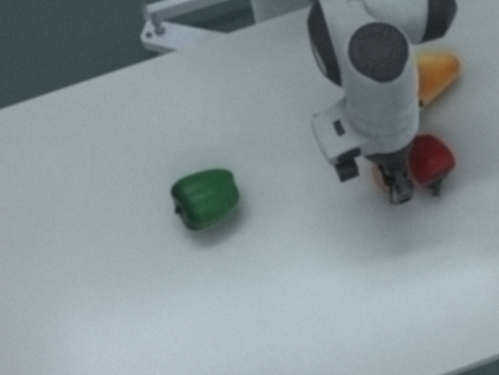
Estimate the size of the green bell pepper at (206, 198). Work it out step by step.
Physical span ~ 9.0 cm
Edge pixels: (174, 209), (238, 188)
Span in the image = sqrt((238 - 174)**2 + (209 - 188)**2) = 67 px
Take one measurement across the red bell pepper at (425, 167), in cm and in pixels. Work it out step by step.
Physical span ~ 7.0 cm
Edge pixels: (416, 185), (441, 140)
Span in the image = sqrt((441 - 416)**2 + (185 - 140)**2) = 51 px
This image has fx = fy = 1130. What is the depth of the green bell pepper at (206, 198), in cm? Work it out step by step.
Depth = focal length * physical span / span in the image = 1130 * 9.0 / 67 = 151.8 cm
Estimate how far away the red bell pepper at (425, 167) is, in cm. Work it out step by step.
Depth = focal length * physical span / span in the image = 1130 * 7.0 / 51 = 155.1 cm
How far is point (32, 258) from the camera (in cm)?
157.2
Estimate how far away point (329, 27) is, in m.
1.324
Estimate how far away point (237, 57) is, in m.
1.691
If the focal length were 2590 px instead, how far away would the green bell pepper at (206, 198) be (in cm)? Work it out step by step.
Depth = focal length * physical span / span in the image = 2590 * 9.0 / 67 = 347.9 cm
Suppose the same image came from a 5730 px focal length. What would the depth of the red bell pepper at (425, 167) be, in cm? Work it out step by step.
Depth = focal length * physical span / span in the image = 5730 * 7.0 / 51 = 786.5 cm
